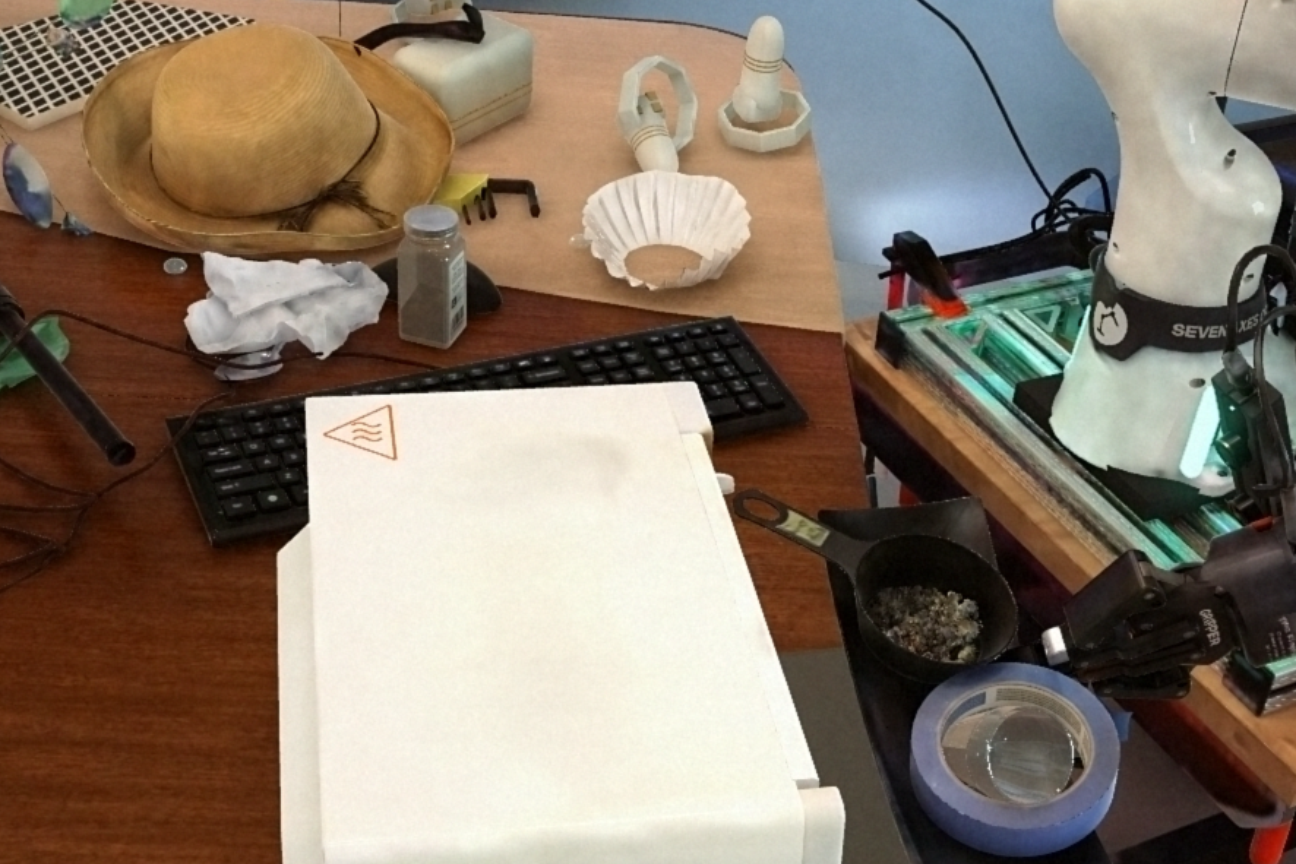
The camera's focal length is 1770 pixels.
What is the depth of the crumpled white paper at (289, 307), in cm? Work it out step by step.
Physical span ≈ 13.8 cm
Edges: (197, 301), (378, 314)
Span in pixels = √((378 − 197)² + (314 − 301)²) = 181 px
Depth = focal length × physical span ÷ span in pixels = 1770 × 13.8 ÷ 181 = 135.0 cm
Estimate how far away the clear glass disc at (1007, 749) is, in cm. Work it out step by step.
Physical span ≈ 4.8 cm
Edges: (1007, 706), (1007, 802)
Span in pixels = 802 − 706 = 96 px
Depth = focal length × physical span ÷ span in pixels = 1770 × 4.8 ÷ 96 = 88.5 cm
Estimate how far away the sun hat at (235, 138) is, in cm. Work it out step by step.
Physical span ≈ 32.3 cm
Edges: (83, 146), (451, 129)
Span in pixels = √((451 − 83)² + (146 − 129)²) = 368 px
Depth = focal length × physical span ÷ span in pixels = 1770 × 32.3 ÷ 368 = 155.4 cm
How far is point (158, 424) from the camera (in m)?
1.303
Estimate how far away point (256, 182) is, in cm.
149.0
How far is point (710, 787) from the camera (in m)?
0.770
